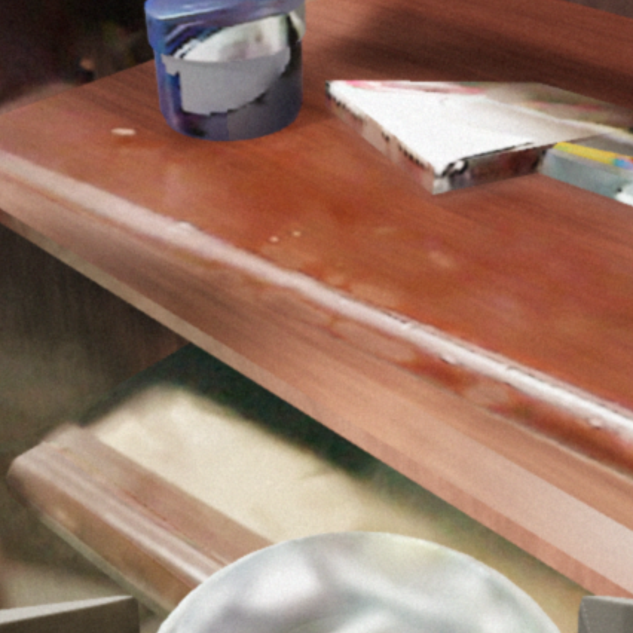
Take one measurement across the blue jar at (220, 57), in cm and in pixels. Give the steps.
True size ≈ 7.1 cm
Opposite edges: (154, 57), (303, 57)
Size in the image = 303 − 154 = 149 px
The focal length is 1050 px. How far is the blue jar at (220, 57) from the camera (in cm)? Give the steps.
Depth = focal length × true size ÷ size in the image = 1050 × 7.1 ÷ 149 = 50.0 cm
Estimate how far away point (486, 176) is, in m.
0.469
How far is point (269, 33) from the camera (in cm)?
48.1
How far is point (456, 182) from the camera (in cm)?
46.4
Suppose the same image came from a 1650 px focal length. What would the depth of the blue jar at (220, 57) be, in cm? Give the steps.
Depth = focal length × true size ÷ size in the image = 1650 × 7.1 ÷ 149 = 78.6 cm
